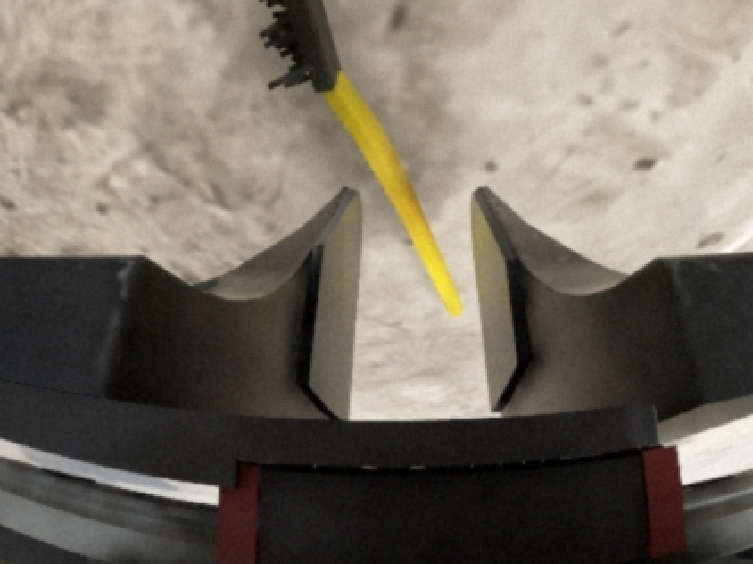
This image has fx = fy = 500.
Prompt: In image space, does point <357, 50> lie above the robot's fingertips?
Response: Yes.

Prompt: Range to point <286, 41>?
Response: Around 10.6 centimetres.

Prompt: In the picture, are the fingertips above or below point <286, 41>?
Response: The fingertips appear below point <286, 41> in the picture.

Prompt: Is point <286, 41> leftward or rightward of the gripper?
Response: Confirmed: left.

